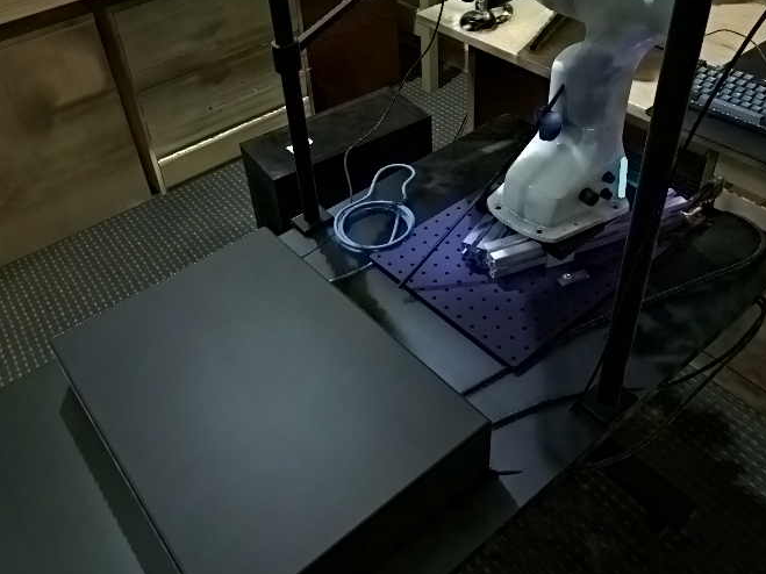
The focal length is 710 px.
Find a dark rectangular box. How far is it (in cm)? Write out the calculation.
Pixel: (221, 385)
Edge pixels: (141, 508), (413, 353)
Apparent size = sqrt((413 - 141)**2 + (508 - 353)**2) = 313 px
Actual size ~ 35.5 cm
Depth = focal length * actual size / apparent size = 710 * 35.5 / 313 = 80.5 cm
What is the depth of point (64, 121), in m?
2.286
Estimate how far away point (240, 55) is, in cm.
255.0
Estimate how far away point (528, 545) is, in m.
1.482
